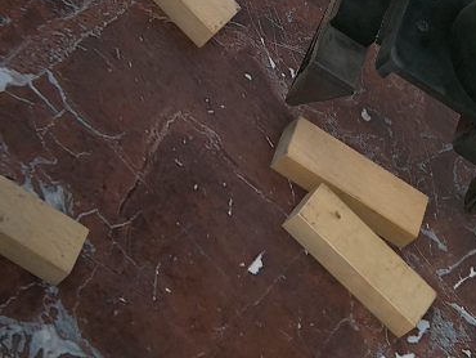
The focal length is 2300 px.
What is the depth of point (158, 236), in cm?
99.8
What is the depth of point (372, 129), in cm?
110.2
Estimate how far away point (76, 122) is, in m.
1.001
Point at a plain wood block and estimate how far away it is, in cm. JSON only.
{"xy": [371, 200], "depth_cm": 106.1}
